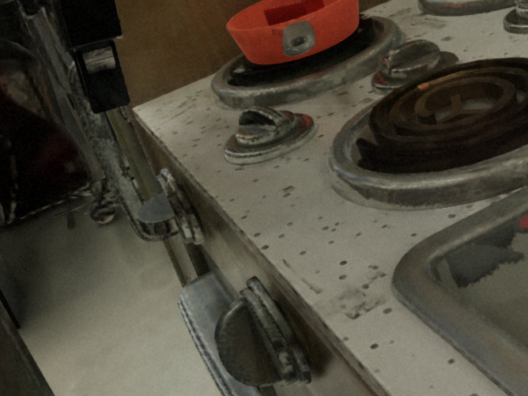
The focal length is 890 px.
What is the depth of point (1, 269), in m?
1.705
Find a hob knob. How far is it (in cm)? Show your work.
Position in the image: (409, 56)
Endpoints: (381, 69), (440, 50)
Span in pixels = √((440 − 381)² + (69 − 50)²) = 62 px
Physical span ≈ 3.6 cm
Depth = focal length × physical span / span in pixels = 890 × 3.6 / 62 = 51.7 cm
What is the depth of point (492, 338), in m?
0.273
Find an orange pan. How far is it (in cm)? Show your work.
Position in the image: (256, 39)
Endpoints: (237, 43), (358, 3)
Span in pixels = √((358 − 237)² + (43 − 3)²) = 127 px
Physical span ≈ 8.2 cm
Depth = focal length × physical span / span in pixels = 890 × 8.2 / 127 = 57.5 cm
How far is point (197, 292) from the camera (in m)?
0.638
